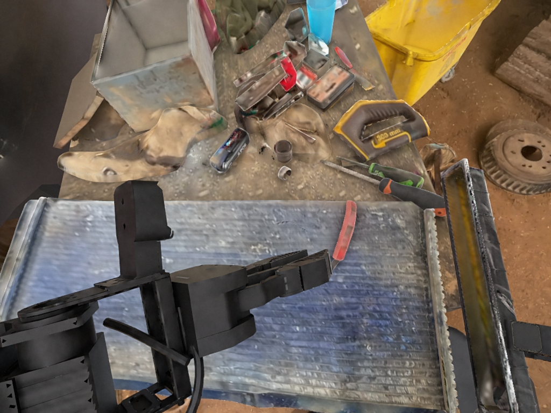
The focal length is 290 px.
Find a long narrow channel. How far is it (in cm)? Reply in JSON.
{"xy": [470, 198], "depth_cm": 34.4}
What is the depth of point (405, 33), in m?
1.49
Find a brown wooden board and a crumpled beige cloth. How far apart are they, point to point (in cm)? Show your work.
Brown wooden board: at (81, 105), depth ≈ 66.6 cm
Crumpled beige cloth: at (133, 164), depth ≈ 63.8 cm
Difference across the image ≈ 19.0 cm
Depth difference = 66.6 - 63.8 = 2.8 cm
Straight-line distance = sqrt(difference across the image^2 + depth difference^2) = sqrt(19.0^2 + 2.8^2) = 19.2 cm
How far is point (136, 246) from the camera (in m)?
0.22
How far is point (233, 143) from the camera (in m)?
0.60
